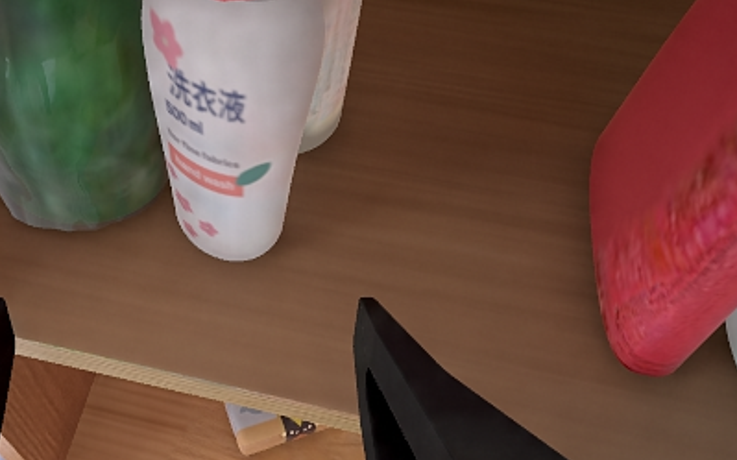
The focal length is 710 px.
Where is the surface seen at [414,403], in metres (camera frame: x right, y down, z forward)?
(0.006, 0.026, 0.109)

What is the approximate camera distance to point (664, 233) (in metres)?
0.254

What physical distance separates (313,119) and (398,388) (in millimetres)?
203

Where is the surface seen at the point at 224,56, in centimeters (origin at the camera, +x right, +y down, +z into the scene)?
(-4.0, -4.8, 19.2)

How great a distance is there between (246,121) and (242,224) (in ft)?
0.198

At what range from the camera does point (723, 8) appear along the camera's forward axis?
24.6 cm

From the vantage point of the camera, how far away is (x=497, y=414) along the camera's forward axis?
0.344 ft

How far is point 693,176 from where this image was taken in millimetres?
240

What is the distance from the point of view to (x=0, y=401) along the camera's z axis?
13.1cm

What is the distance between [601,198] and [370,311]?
201 mm

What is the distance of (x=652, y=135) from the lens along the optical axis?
27.7cm

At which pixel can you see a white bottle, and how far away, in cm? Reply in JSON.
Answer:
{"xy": [244, 61], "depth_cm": 19.2}

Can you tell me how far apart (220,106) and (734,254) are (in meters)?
0.156

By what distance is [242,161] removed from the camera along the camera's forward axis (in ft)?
0.745

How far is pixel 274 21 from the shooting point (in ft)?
0.617
